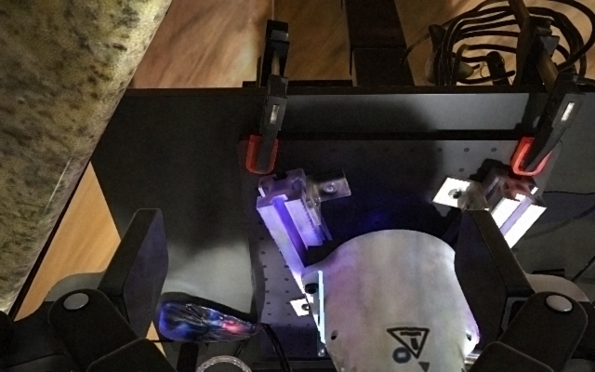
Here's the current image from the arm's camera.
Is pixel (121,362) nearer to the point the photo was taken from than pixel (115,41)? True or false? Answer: true
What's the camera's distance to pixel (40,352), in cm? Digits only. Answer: 10.3
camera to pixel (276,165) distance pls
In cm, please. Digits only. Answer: 50.6
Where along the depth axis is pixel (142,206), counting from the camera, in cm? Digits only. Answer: 56.8
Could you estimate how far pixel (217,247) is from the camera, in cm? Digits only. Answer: 61.3
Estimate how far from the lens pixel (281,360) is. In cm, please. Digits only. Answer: 56.8
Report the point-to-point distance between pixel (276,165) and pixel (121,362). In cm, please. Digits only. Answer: 42.1
